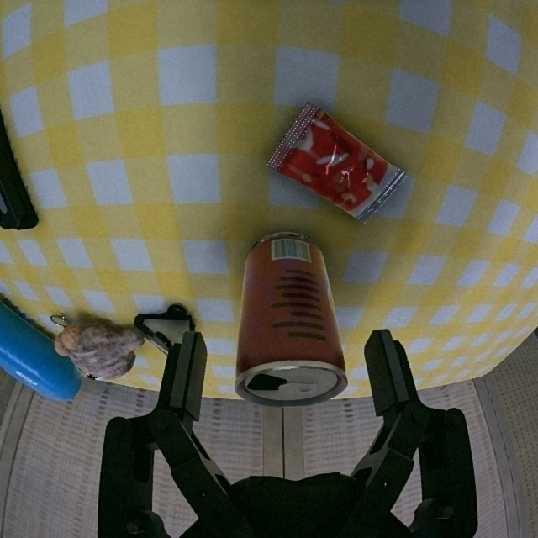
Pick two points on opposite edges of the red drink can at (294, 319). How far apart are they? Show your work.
Real span ≈ 4.6 cm
Edge pixels: (239, 319), (337, 319)
Apparent span = 337 − 239 = 98 px
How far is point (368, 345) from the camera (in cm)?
12.1
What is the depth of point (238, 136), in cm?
11.8
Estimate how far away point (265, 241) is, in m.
0.15
